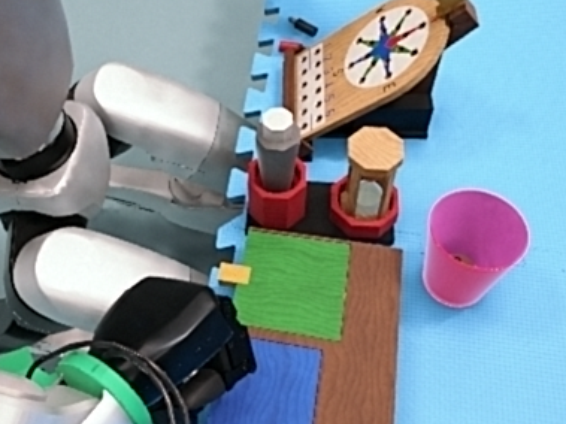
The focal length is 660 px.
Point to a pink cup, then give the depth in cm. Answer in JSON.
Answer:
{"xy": [505, 230], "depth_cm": 55.6}

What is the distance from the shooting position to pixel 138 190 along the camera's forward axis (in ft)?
2.986

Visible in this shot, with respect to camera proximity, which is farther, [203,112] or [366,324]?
[203,112]

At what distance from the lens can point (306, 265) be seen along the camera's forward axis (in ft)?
1.869

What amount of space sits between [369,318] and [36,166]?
1.144 feet

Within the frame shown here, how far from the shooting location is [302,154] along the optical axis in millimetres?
659

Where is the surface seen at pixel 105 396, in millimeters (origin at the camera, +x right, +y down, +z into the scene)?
(-103, 107, 379)

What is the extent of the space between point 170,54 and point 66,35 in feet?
2.266

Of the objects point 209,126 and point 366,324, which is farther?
point 209,126

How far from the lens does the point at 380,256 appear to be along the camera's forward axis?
57.5cm

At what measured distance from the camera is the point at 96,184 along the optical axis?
2.253 feet

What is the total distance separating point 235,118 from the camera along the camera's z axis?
814 millimetres

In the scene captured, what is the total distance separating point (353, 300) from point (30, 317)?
323mm

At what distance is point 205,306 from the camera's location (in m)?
0.421

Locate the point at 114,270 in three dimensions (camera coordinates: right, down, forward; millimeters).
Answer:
(-166, 58, 639)

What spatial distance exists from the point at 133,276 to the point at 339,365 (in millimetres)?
233

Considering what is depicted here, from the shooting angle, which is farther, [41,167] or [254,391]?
[41,167]

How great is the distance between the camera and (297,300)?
55.1 cm

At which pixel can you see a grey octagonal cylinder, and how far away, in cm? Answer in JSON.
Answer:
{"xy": [280, 133], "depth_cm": 52.5}
